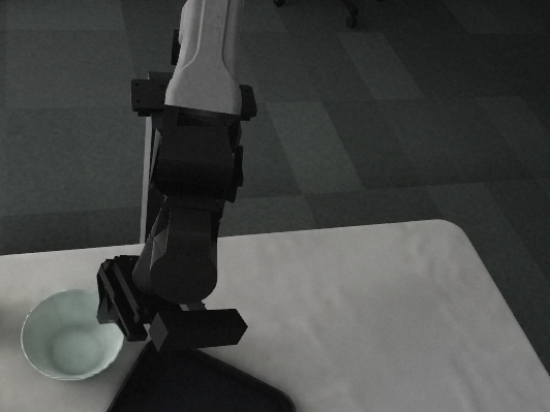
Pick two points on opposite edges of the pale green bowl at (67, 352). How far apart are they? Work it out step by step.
True size ≈ 10.9 cm
Edge pixels: (45, 298), (92, 375)
Size in pixels = √((92 − 45)² + (375 − 298)²) = 90 px
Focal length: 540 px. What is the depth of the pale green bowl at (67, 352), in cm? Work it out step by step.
Depth = focal length × true size / size in pixels = 540 × 10.9 / 90 = 65.4 cm
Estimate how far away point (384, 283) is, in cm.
80.6
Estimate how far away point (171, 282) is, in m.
0.453
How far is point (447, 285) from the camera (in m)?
0.822
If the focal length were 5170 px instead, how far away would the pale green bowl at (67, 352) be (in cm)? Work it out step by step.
Depth = focal length × true size / size in pixels = 5170 × 10.9 / 90 = 626.1 cm
